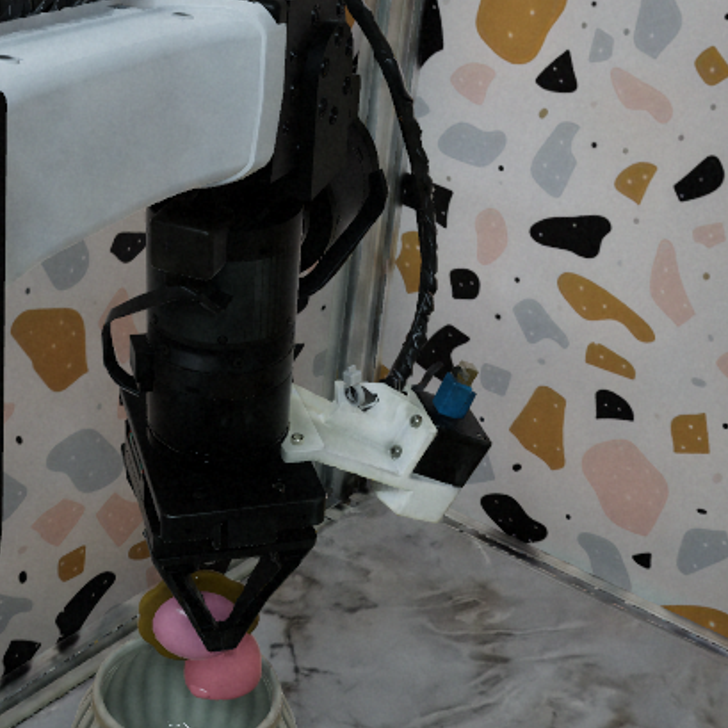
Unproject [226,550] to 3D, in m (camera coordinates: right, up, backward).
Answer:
(-0.053, -0.073, -0.520)

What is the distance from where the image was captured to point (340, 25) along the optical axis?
17.49 inches

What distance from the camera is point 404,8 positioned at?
2.613ft

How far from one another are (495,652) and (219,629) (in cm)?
24.4

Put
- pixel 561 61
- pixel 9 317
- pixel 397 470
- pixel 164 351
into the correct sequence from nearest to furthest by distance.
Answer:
pixel 164 351 → pixel 397 470 → pixel 9 317 → pixel 561 61

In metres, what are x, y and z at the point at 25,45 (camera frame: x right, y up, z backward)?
(-0.079, 0.074, -0.313)

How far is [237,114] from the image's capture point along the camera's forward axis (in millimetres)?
400

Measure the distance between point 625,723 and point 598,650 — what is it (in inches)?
2.43

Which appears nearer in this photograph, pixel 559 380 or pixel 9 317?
pixel 9 317

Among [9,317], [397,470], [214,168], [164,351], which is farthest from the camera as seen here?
[9,317]

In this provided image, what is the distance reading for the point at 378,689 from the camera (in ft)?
2.36

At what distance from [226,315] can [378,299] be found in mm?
424

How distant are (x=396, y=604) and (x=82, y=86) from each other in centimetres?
52.4

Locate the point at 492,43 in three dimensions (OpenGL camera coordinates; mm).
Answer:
(74, 186, -800)

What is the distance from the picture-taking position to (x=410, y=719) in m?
0.70

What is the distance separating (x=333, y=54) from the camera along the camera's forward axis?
17.48 inches

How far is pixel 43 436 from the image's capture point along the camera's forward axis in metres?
0.72

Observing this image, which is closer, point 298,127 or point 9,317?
point 298,127

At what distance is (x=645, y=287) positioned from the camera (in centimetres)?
79.3

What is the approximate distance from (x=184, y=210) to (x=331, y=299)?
438mm

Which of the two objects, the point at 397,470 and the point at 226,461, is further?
the point at 397,470

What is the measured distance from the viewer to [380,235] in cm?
86.1

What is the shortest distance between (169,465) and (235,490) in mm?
30
